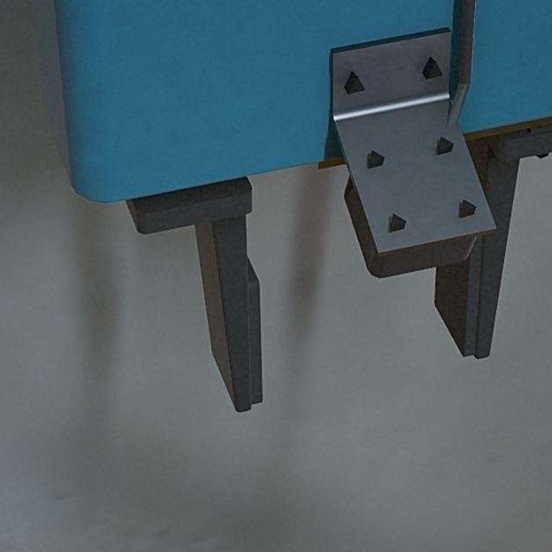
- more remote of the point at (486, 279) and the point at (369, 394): the point at (369, 394)
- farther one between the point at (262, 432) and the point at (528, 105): the point at (262, 432)
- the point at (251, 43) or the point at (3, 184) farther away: the point at (3, 184)
